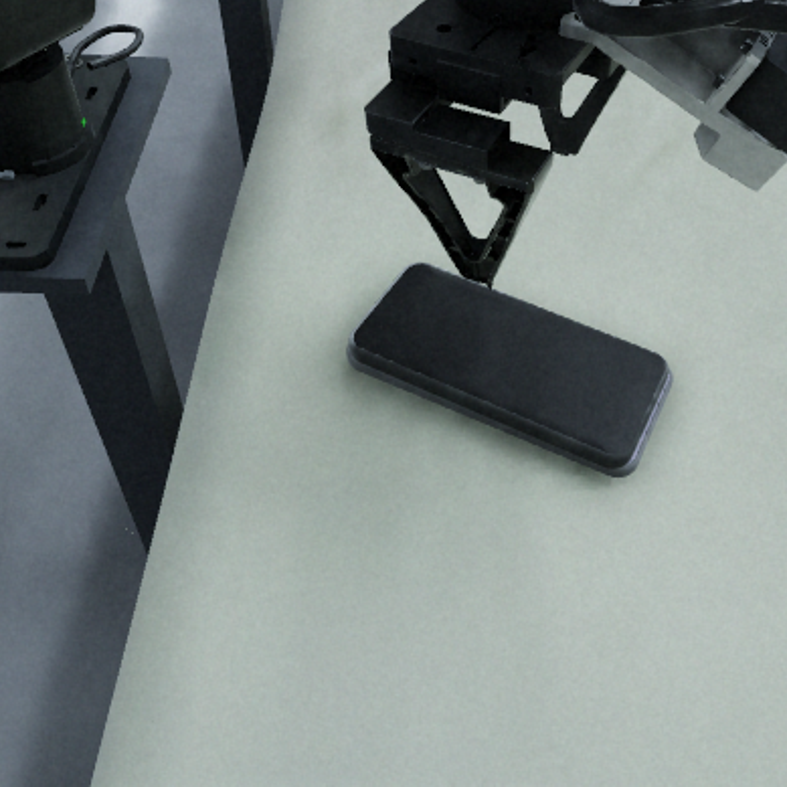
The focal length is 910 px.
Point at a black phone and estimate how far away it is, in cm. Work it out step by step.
Position in the image: (599, 371)
Endpoints: (376, 300), (649, 418)
Apparent size = sqrt((649 - 376)^2 + (418 - 300)^2) = 297 px
Physical size: about 15.6 cm
Depth = focal length * physical size / apparent size = 910 * 15.6 / 297 = 47.8 cm
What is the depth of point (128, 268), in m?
0.636
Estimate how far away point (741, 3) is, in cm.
27.9
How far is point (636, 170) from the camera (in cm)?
61.8
